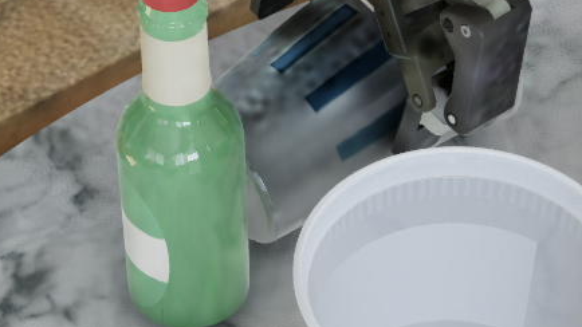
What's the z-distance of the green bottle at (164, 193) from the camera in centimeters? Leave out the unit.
96.2
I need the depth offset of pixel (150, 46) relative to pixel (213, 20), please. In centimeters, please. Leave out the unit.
-26.9
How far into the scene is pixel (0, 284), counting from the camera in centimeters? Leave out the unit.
104.0
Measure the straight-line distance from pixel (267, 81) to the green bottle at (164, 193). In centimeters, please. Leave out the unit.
8.2
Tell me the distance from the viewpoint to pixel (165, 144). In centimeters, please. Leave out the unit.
95.2
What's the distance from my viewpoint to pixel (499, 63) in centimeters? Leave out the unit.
95.7
